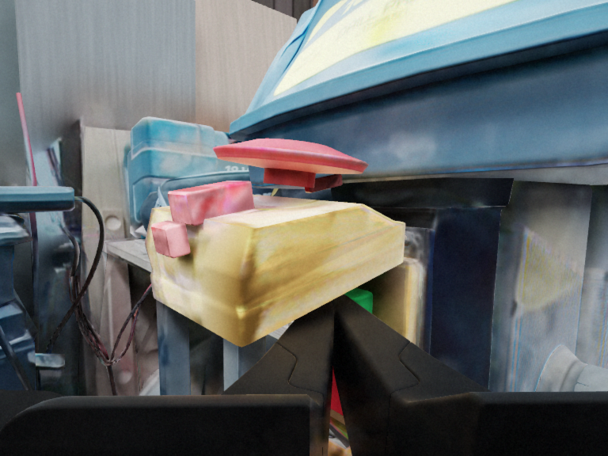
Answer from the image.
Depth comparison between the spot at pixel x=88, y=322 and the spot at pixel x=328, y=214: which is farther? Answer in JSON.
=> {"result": "spot at pixel x=88, y=322"}
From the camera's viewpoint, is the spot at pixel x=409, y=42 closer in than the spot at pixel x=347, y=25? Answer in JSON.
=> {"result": true}
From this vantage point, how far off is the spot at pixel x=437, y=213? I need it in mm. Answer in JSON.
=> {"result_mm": 114}
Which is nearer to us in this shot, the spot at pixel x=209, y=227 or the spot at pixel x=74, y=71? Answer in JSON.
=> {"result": "spot at pixel x=209, y=227"}
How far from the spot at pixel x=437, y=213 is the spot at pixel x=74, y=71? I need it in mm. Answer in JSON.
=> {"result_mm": 982}
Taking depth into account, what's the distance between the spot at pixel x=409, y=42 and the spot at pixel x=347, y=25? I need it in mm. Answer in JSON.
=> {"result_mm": 37}
